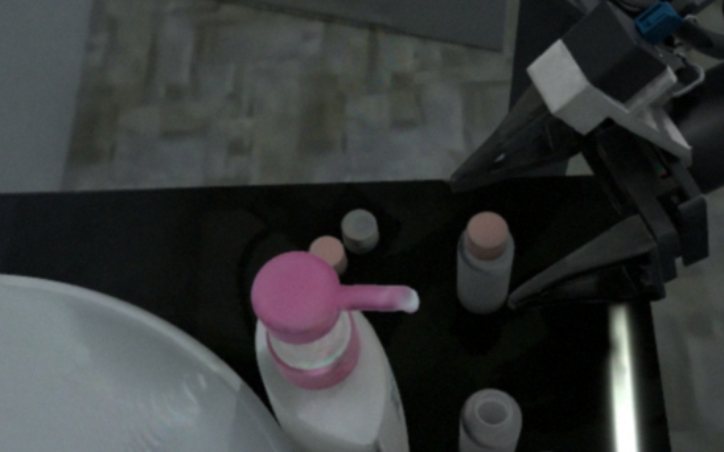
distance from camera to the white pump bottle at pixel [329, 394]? 366 millimeters.
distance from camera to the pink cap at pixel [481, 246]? 503 millimeters.
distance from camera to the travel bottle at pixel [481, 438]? 470 millimeters.
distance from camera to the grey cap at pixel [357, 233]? 592 millimeters.
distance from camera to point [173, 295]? 605 millimeters.
